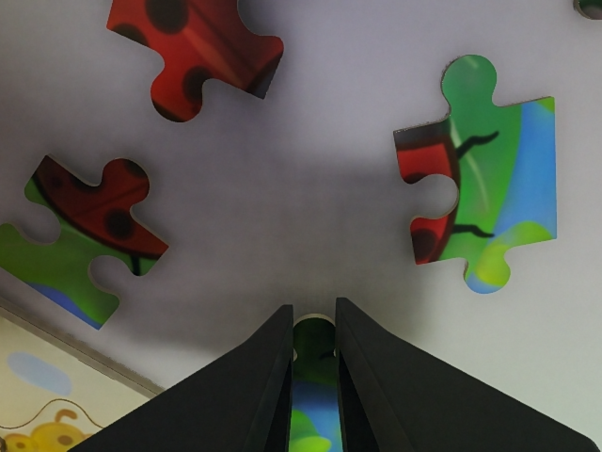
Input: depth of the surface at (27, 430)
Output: 157 millimetres
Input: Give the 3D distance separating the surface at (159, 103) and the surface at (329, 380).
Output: 90 millimetres
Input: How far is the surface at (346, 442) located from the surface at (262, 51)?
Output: 93 millimetres
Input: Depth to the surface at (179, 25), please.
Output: 106 millimetres
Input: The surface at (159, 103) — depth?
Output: 113 millimetres
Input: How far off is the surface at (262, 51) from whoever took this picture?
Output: 108 millimetres
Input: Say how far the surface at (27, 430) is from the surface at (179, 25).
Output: 149 millimetres
